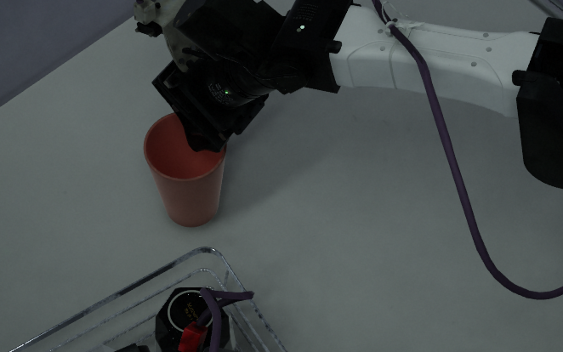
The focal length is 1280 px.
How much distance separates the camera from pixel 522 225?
145.2cm

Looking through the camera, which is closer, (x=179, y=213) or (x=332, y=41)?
(x=332, y=41)

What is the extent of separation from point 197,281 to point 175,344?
18.4 cm

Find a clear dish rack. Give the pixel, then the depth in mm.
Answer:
[196, 252], 1305 mm

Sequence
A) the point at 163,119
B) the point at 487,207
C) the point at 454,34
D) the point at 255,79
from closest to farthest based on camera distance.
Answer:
the point at 454,34 → the point at 255,79 → the point at 163,119 → the point at 487,207

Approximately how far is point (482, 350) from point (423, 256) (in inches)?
5.04

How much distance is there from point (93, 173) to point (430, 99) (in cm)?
57.7

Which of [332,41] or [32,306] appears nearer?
[332,41]

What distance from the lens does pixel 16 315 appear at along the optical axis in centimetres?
139.3

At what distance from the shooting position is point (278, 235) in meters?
1.445

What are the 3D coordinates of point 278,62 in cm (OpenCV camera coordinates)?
(-0.3, -10.3, 116.2)

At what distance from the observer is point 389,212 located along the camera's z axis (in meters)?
1.461

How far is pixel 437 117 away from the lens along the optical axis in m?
1.010

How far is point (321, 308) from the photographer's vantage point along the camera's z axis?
1.398 metres

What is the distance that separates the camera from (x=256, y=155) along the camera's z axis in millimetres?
1500

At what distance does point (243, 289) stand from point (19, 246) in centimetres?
30.3

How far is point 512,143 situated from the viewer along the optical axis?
150.9 cm

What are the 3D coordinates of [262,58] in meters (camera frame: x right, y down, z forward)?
(-0.018, -0.110, 1.191)
